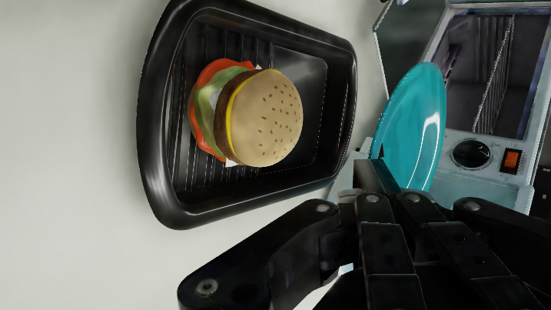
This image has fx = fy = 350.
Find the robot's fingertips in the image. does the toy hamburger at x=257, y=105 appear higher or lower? higher
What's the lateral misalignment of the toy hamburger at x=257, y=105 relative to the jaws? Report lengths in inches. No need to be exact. left: 2 inches
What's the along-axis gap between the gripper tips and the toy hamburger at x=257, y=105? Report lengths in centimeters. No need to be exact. 6 centimeters
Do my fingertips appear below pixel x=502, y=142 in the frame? yes
